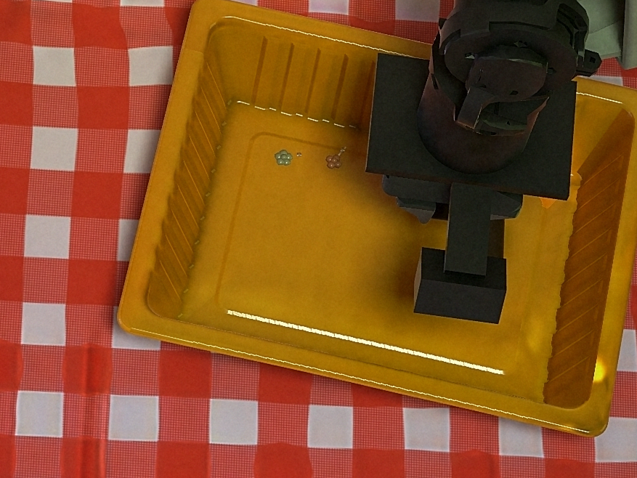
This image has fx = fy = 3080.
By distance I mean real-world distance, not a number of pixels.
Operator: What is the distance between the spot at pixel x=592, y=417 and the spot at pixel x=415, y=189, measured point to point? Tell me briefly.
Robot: Best guess: 0.5 feet.
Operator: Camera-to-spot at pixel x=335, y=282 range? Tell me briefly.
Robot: Roughly 5.5 feet from the viewpoint.
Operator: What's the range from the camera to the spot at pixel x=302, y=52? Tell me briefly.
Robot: Roughly 5.5 feet.
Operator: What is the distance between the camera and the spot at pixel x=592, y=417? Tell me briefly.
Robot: 5.2 feet or so.
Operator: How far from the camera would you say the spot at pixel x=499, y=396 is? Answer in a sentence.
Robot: The camera is 5.2 feet from the spot at pixel x=499, y=396.
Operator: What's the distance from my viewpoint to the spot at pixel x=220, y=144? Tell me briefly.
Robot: Looks like 5.6 feet.
